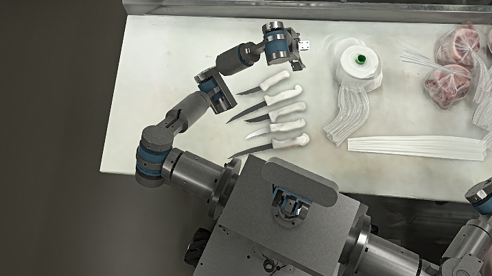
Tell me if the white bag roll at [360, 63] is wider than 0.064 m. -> yes
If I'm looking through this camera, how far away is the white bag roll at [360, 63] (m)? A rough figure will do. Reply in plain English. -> Looks like 1.6 m.
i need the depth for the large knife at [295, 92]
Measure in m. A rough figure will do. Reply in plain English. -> Approximately 1.7 m.
